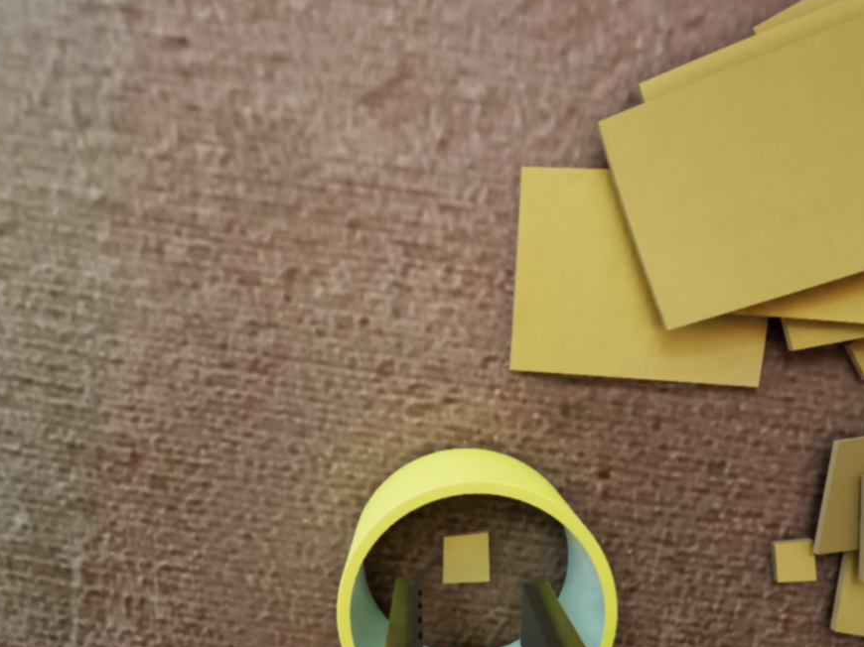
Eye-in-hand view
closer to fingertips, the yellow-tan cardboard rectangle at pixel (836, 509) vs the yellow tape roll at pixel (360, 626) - the yellow tape roll
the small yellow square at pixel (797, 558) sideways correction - right by 121mm
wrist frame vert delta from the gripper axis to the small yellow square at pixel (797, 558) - up by 2mm
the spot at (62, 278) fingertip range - 177mm
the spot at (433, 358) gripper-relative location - left by 10mm, up by 74mm and forward by 24mm
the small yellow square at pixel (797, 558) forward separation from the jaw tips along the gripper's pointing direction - 21mm
